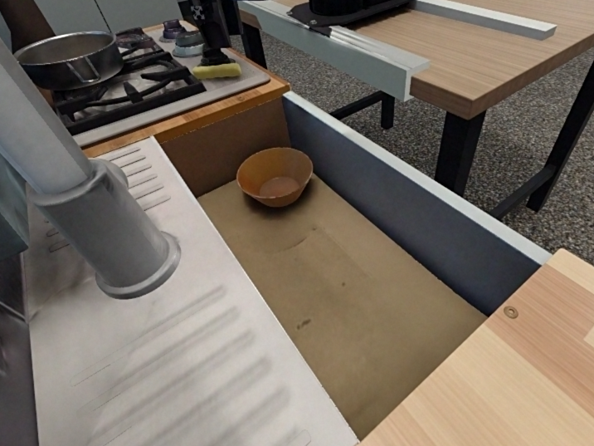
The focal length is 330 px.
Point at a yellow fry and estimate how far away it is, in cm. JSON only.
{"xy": [233, 70], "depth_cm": 38.3}
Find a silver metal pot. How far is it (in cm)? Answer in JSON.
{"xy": [51, 63], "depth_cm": 31.7}
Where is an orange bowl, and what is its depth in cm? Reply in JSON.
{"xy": [261, 180], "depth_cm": 40.3}
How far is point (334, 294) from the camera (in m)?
0.300
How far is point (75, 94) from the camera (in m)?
0.390
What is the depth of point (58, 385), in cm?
16.4
